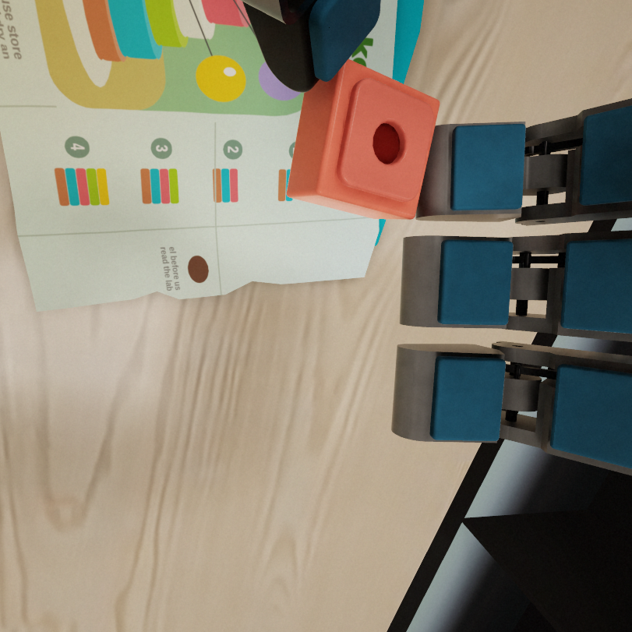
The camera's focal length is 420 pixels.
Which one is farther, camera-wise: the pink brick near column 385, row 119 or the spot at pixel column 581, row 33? spot at pixel column 581, row 33
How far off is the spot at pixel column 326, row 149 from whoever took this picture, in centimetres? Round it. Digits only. 10
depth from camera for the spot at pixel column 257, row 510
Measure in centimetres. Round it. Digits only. 34
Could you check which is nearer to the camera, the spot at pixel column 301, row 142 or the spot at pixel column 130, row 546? spot at pixel column 301, row 142
